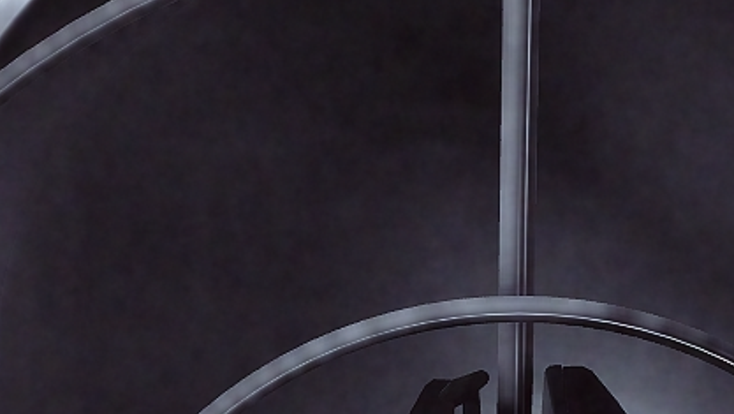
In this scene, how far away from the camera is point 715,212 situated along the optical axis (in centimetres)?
16.7

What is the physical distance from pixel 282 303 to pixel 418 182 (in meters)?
0.020

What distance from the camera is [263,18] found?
16.6 centimetres

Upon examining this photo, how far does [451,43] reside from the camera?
166 millimetres

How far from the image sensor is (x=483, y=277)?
0.169m

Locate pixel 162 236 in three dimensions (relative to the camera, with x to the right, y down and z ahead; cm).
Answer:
(-2.2, 0.3, 17.0)

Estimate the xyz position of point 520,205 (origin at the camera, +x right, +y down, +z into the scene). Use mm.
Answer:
(10, 0, 97)

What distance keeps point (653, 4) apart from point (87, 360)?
0.239 ft

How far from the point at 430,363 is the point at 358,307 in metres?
0.010

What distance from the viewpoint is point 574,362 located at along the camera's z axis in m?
0.170

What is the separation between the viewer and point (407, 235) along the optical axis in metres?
0.169

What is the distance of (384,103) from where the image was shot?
0.167m

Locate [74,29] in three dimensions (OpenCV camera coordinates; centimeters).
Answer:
(-1.8, -1.1, 9.4)

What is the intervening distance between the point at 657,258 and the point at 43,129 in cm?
6.8

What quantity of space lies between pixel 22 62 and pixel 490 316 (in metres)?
0.033

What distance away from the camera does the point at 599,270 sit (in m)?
0.168

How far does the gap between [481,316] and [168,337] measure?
8.1 centimetres

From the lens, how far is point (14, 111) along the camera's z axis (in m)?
0.169
